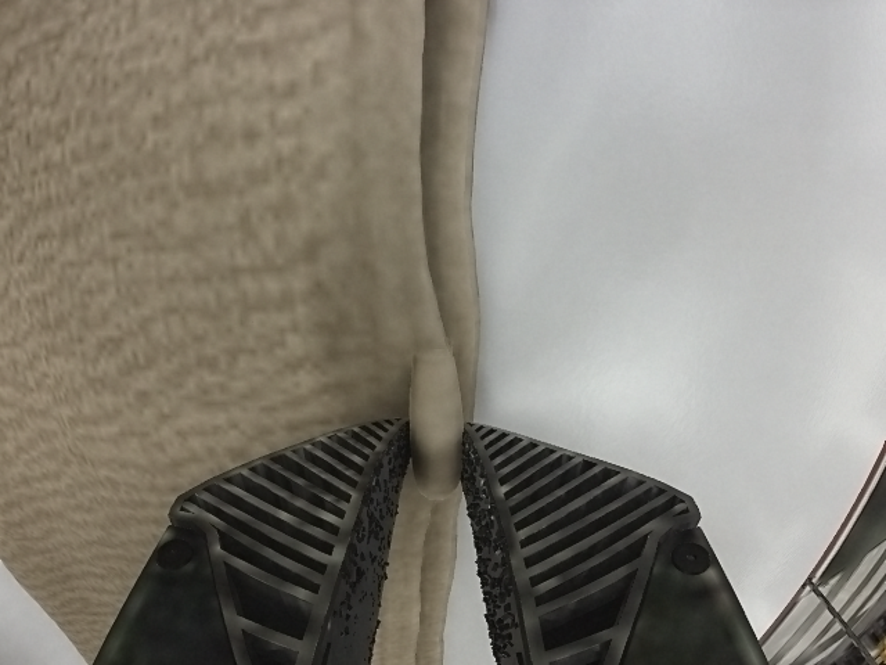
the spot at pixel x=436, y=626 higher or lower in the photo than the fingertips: lower
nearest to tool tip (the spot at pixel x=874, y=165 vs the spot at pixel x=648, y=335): spot at pixel x=648, y=335
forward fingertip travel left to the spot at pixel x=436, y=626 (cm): 0.6
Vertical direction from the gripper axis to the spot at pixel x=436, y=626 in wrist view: down
